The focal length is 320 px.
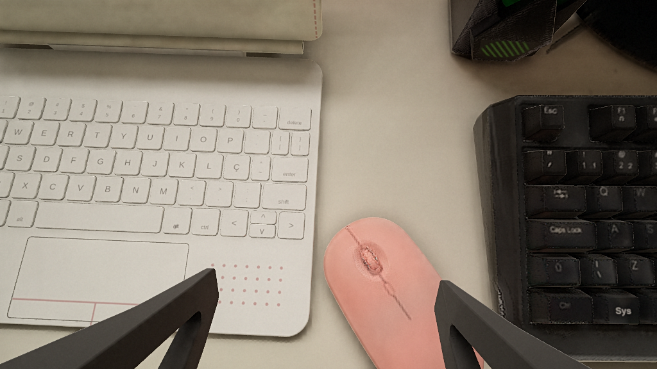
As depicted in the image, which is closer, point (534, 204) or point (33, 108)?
point (534, 204)

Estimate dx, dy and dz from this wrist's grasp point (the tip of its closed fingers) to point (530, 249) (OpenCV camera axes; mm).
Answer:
(111, -2, 60)

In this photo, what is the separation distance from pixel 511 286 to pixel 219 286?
0.168 metres

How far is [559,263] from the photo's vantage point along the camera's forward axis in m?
0.164

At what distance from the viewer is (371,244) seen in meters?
0.184

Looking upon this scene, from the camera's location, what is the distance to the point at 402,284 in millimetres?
174

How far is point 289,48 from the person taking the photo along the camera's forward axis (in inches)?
8.66

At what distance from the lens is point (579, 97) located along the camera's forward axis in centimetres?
18.2

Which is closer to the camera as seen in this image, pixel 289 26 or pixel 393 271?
pixel 393 271

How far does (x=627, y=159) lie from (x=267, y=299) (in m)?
0.212

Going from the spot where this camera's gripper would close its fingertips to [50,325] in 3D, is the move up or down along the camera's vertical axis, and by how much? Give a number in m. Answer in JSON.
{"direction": "down", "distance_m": 0.046}

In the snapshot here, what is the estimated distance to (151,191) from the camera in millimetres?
204

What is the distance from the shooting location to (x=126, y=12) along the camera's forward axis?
19.9 centimetres

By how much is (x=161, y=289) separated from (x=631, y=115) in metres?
0.281

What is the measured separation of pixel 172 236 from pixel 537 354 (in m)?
0.193

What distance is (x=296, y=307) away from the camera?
0.613 ft

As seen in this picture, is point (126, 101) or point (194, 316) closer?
point (194, 316)

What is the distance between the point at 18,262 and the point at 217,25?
192 millimetres

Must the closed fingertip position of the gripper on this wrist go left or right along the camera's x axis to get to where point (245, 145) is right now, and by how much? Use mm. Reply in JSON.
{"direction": "left", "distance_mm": 55}

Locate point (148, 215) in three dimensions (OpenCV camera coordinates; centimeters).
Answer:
(-11.3, 2.0, 19.9)

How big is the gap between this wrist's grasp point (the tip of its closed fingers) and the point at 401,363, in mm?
86

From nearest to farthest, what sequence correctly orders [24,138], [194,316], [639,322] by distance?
[194,316] → [639,322] → [24,138]

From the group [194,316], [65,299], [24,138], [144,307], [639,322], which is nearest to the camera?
[144,307]

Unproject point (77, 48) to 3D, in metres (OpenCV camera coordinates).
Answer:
(-0.180, -0.098, 0.227)

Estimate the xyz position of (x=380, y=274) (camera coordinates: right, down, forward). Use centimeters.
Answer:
(2.9, 5.0, 17.7)

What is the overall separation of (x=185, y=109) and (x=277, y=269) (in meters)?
0.125

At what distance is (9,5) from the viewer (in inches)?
7.76
